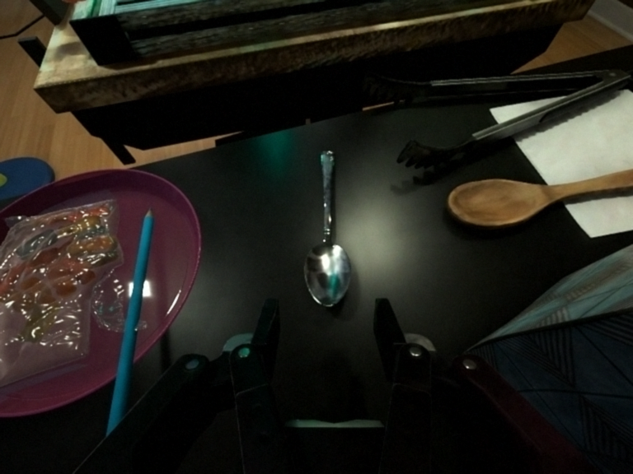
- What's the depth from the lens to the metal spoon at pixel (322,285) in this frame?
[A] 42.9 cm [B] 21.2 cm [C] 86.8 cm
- B
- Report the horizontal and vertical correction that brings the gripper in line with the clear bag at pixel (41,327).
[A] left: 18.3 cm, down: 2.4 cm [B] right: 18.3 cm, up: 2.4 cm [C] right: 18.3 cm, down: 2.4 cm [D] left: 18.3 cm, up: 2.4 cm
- A
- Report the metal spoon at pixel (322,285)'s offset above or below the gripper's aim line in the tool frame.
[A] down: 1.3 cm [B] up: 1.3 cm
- A
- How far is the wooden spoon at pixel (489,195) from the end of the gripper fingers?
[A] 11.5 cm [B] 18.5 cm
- B
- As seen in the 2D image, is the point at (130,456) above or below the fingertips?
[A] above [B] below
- B
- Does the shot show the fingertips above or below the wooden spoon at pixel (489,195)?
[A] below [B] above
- A
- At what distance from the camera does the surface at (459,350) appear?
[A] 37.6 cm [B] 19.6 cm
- B
